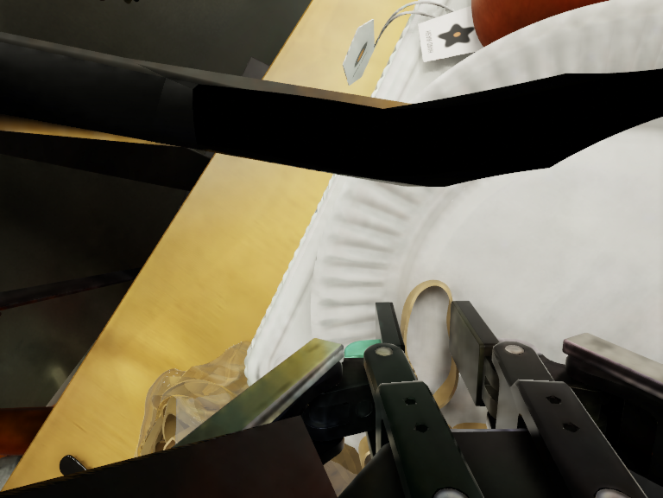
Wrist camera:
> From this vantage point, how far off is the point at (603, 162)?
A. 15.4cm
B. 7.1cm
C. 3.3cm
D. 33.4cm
A. 15.4cm
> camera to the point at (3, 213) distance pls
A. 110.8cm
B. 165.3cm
A. 110.8cm
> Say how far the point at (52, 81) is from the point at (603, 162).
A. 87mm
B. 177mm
B. 177mm
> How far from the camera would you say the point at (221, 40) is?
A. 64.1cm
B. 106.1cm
B. 106.1cm
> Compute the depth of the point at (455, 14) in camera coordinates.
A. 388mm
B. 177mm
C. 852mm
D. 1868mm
B. 177mm
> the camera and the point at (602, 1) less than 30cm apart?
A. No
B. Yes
B. Yes
